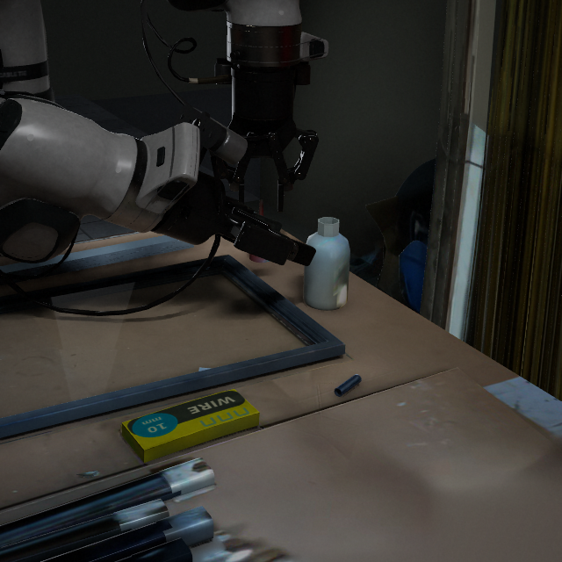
So how far away from us is the glue bottle at (335, 256) in this picture, in centimeters? Digits only. 103.9
How far off is pixel (3, 244) from whoever took this picture, in centimeters? Digits only. 91.1
Can you tell if pixel (43, 168) is more than 50 centimeters away from the camera? Return a boolean. True
Distance, the glue bottle at (335, 256) to pixel (285, 488), in centimeters? Digits only. 35.3
I want to know how far pixel (3, 244) is from pixel (548, 556). (in centimeters) Digits only. 57.5
How do pixel (169, 378) and pixel (548, 556) compare, which is closer to the camera? pixel (548, 556)
Distance, pixel (169, 378) to pixel (0, 422), in centimeters? Digits only. 16.1
Which has more distance from the camera: pixel (285, 488) or pixel (226, 135)? pixel (226, 135)
